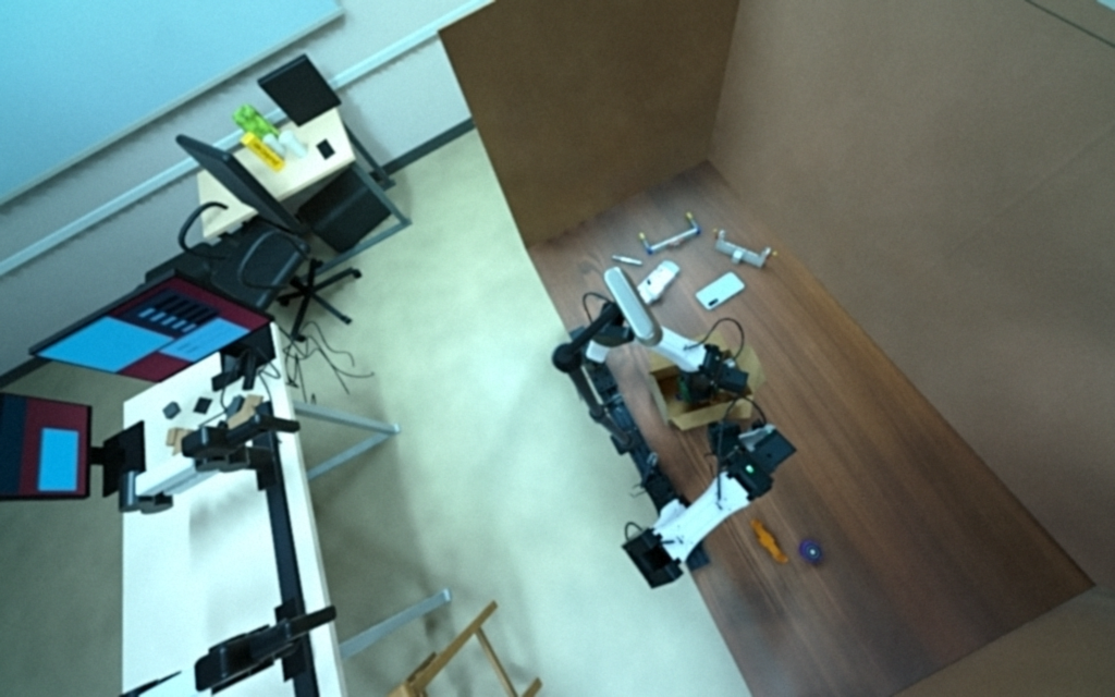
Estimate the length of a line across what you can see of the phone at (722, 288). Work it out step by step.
True size ≈ 14.9 cm
Edge pixels: (701, 303), (738, 279)
Apparent size = √((738 - 701)² + (303 - 279)²) = 44 px
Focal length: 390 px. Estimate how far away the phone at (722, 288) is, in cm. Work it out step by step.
Distance from the camera = focal length · true size / apparent size = 390 · 14.9 / 44 = 132.1 cm
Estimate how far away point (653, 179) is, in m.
1.479
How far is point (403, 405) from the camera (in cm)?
223.4
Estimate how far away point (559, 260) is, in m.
1.482
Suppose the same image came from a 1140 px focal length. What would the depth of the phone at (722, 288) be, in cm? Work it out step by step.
Distance from the camera = focal length · true size / apparent size = 1140 · 14.9 / 44 = 386.0 cm
